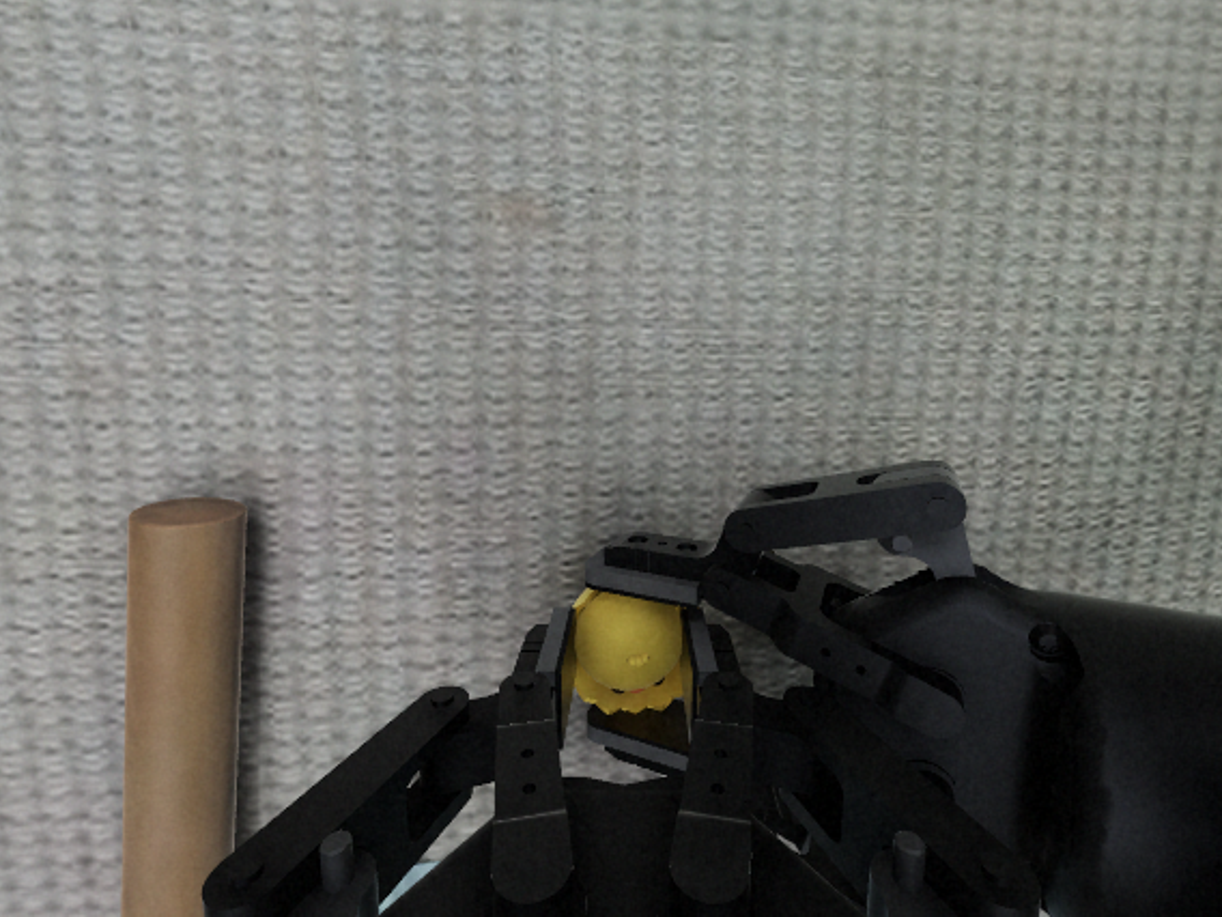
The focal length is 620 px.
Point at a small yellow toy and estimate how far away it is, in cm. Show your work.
Pixel: (627, 627)
Opposite edges: (618, 692), (636, 598)
Span in the image = √((636 - 618)² + (692 - 598)²) = 96 px
True span ≈ 2.7 cm
Distance = focal length · true span / span in the image = 620 · 2.7 / 96 = 17.4 cm
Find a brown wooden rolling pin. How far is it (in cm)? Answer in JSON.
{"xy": [196, 780], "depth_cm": 17.9}
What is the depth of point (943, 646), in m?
0.15
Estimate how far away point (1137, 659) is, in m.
0.13
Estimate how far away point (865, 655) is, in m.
0.15
